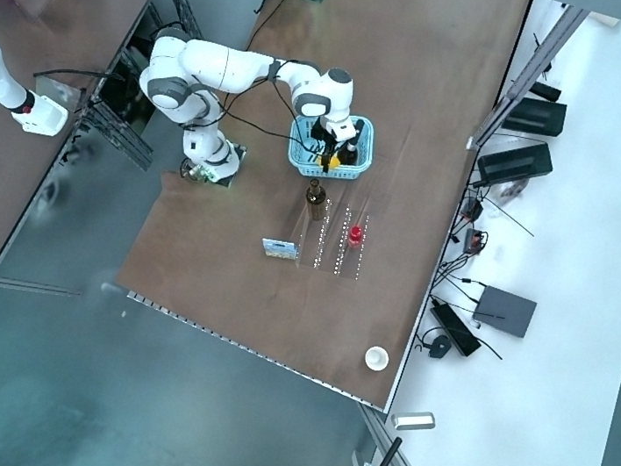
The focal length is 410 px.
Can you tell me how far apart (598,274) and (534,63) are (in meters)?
0.907

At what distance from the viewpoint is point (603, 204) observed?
1.695 meters

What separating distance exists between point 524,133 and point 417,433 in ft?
4.278

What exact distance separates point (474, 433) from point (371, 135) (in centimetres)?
117.7

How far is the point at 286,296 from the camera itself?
1644mm

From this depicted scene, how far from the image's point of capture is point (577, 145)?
175.8 centimetres

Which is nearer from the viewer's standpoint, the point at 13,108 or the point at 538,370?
the point at 538,370

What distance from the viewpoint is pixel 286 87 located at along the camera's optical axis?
6.116ft

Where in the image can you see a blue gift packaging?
(274, 251)

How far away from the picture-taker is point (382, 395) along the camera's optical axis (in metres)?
1.541

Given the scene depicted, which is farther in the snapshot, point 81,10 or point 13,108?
point 81,10

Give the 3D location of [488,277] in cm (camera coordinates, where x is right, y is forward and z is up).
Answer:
(70.6, 163.8, -17.8)

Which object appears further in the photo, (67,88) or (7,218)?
(67,88)

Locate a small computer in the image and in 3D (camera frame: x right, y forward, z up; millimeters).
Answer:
[509, 309], at (757, 1573, -291)

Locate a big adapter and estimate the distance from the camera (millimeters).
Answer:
(468, 346), 1528 millimeters

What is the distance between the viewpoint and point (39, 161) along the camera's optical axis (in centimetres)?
181.2

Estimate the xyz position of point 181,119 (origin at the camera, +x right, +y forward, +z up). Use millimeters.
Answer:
(-414, 1298, 362)

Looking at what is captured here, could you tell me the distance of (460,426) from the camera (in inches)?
59.60

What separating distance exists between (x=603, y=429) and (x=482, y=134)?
1175 millimetres

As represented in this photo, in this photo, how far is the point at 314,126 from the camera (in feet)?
4.341

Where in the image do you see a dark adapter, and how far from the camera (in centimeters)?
[437,350], 156.6 centimeters

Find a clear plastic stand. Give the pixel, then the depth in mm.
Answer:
(317, 241), 1538 mm
